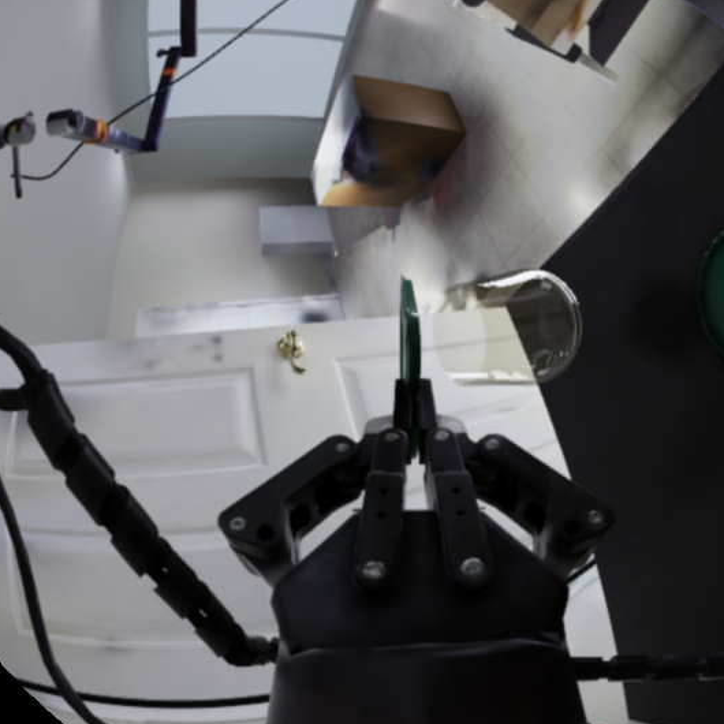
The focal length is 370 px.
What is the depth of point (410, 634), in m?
0.065
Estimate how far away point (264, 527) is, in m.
0.093
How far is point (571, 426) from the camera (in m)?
0.285
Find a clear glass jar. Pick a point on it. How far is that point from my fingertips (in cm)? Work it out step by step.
Where the fingertips would meet: at (412, 394), depth ≈ 17.7 cm
Clear glass jar: at (518, 339), depth ≈ 22.5 cm
Ahead = object depth − fingertip depth = 22.5 − 17.7 = 4.8 cm
Right of the fingertips ≈ 6.9 cm
Down from the fingertips ≈ -2.3 cm
Total distance = √(ahead² + right² + down²) = √(4.8² + 6.9² + (-2.3)²) = 8.7 cm
